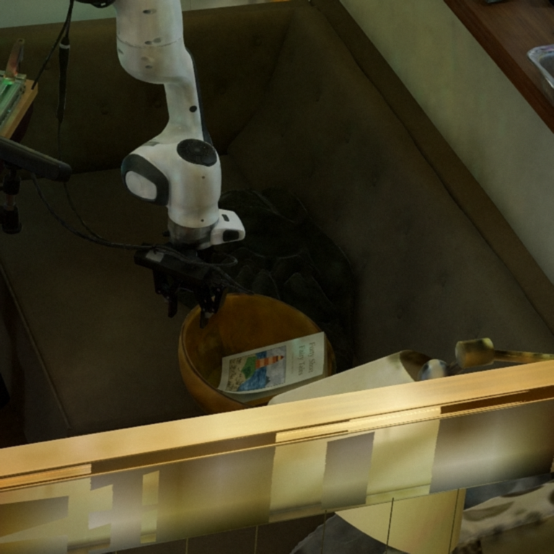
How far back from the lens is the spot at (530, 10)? About 3.88 metres
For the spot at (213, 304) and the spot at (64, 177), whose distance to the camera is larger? The spot at (213, 304)
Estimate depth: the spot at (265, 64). About 4.55 metres
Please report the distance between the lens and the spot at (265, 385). About 3.86 metres
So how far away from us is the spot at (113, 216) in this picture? About 4.38 metres
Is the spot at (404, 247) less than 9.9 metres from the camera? Yes
